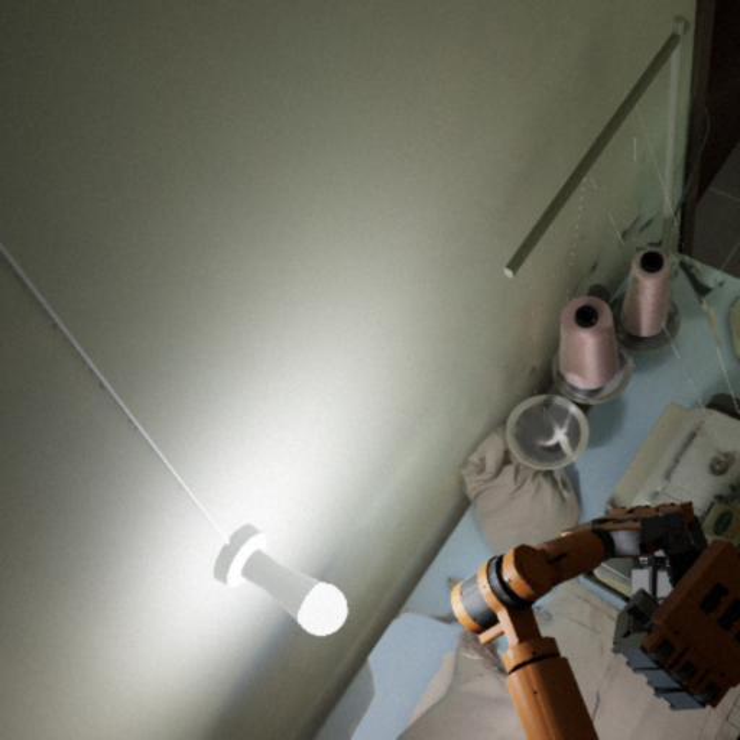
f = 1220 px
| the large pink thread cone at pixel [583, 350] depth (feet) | 6.1 |
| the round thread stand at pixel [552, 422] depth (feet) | 6.4 |
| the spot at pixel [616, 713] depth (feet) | 6.0 |
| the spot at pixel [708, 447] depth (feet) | 5.9 |
